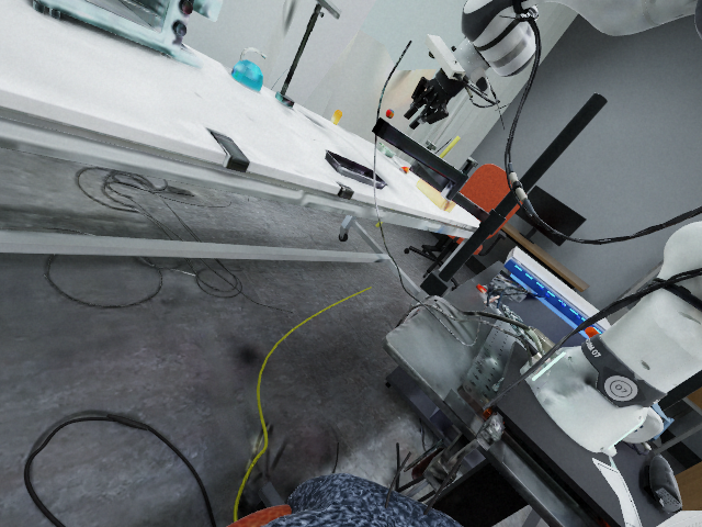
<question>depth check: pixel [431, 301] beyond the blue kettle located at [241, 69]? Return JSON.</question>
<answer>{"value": true}</answer>
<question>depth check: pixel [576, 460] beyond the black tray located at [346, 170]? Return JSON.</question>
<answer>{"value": false}</answer>
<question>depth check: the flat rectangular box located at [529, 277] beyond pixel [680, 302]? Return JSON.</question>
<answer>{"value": true}</answer>
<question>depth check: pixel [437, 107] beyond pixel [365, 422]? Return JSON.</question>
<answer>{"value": false}</answer>
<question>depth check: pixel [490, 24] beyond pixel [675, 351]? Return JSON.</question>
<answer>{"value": true}</answer>
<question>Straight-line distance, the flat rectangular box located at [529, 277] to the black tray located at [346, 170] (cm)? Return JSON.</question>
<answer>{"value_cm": 64.2}</answer>
